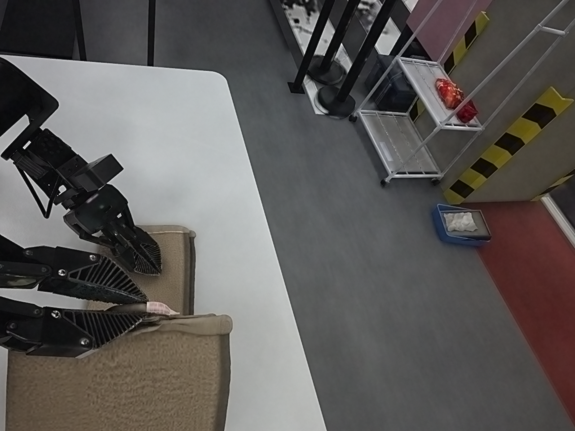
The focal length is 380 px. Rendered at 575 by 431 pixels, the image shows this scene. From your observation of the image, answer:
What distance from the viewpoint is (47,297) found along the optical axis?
61.5 centimetres

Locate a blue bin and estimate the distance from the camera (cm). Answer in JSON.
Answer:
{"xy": [445, 234], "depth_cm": 206.2}

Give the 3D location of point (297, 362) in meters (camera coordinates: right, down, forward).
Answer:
(0.017, 0.260, 0.675)

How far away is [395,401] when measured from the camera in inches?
59.87

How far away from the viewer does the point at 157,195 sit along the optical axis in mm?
780

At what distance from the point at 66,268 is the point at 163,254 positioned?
1.455 ft

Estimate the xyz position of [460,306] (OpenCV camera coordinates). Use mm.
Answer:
(857, 450, 1894)

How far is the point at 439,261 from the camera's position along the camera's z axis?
202.0 centimetres

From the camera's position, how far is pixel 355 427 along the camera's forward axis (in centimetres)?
141.7

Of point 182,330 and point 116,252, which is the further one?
point 116,252

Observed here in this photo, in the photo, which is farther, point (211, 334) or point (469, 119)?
point (469, 119)

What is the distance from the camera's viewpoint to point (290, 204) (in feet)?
6.318

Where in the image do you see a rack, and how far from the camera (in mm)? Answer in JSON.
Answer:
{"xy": [413, 155], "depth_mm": 2020}

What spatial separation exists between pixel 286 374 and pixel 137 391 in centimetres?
38.3

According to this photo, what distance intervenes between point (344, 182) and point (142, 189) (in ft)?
4.909

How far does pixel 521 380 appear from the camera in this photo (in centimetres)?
175.9

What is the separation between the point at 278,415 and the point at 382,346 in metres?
1.128

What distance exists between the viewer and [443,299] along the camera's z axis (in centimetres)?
188.5

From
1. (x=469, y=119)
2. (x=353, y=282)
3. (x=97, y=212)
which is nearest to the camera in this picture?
(x=97, y=212)
